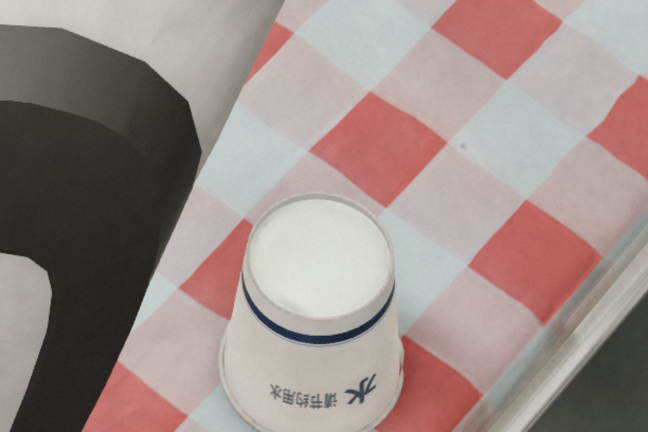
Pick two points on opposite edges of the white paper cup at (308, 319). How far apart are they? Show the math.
Actual span: about 6.3 cm
Edge pixels: (230, 319), (397, 319)
Apparent span = 397 - 230 = 167 px
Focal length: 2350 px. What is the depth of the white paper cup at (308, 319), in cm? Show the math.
Distance = focal length * actual span / apparent span = 2350 * 6.3 / 167 = 88.7 cm
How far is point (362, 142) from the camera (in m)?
0.957
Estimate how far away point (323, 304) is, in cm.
83.0
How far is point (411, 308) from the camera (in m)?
0.926
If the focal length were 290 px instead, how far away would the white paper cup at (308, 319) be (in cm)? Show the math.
Distance = focal length * actual span / apparent span = 290 * 6.3 / 167 = 10.9 cm
